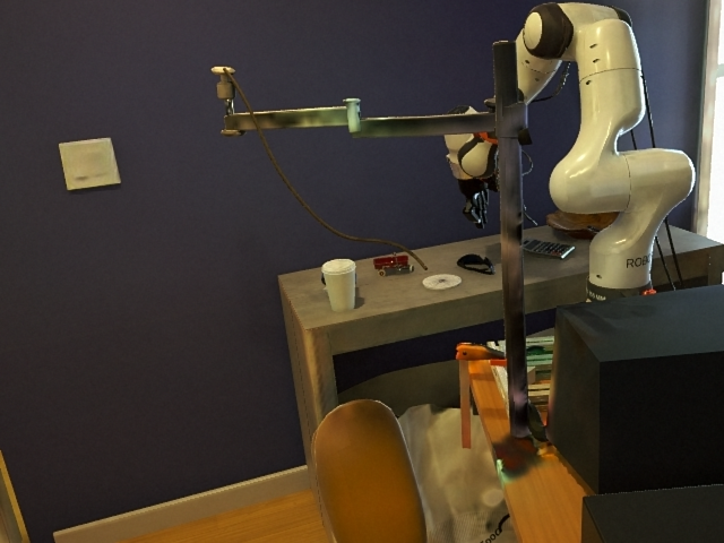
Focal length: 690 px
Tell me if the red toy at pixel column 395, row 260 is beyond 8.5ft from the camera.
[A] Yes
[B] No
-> [B]
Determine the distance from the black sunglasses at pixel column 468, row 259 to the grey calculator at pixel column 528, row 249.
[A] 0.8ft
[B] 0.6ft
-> [B]
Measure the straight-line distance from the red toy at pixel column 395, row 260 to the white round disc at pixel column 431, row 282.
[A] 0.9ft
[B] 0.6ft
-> [B]
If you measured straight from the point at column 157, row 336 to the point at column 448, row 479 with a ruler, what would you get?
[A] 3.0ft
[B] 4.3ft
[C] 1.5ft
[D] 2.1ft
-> [A]
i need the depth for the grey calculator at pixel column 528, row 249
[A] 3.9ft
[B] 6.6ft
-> [B]
